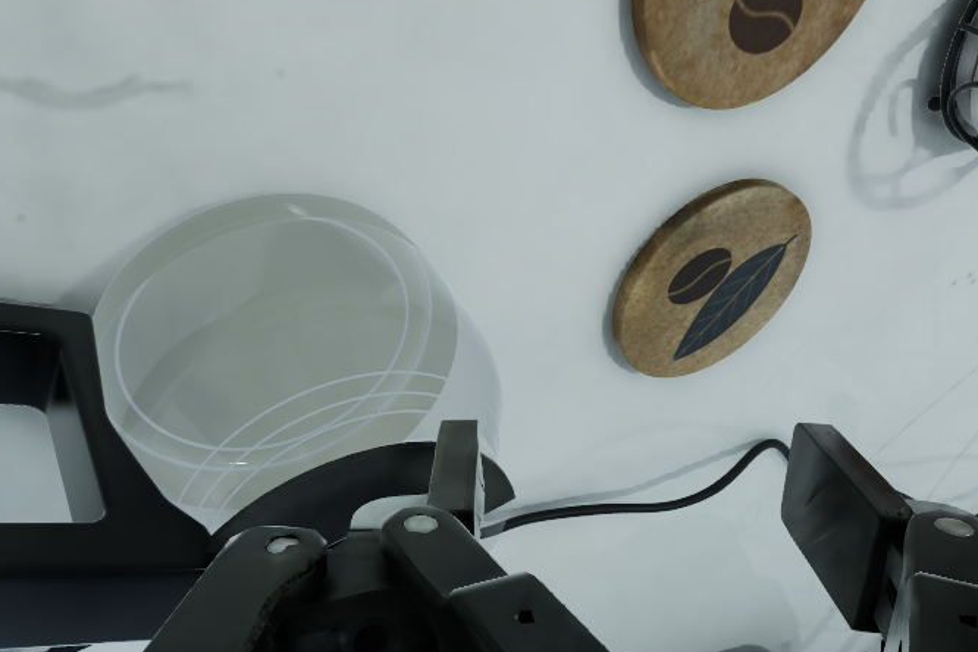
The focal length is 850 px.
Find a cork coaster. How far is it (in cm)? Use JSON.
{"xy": [712, 275], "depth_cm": 36.0}
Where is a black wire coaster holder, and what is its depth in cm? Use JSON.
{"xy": [944, 103], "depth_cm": 35.4}
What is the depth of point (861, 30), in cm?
31.7
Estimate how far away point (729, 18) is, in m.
0.275
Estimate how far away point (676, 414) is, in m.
0.438
